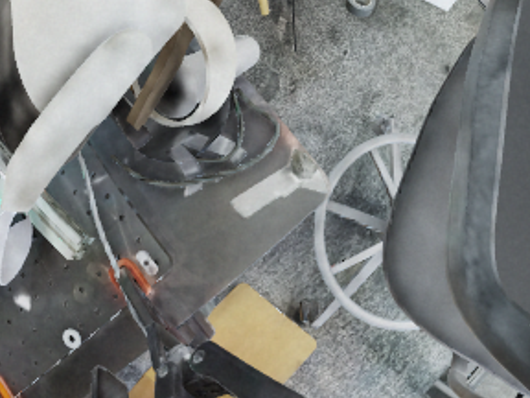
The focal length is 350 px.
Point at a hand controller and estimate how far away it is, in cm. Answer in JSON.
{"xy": [223, 52], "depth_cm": 20.1}
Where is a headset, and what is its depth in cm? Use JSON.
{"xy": [72, 19], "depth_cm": 11.8}
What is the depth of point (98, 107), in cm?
14.1
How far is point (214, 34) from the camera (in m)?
0.195
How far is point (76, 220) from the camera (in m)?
0.287
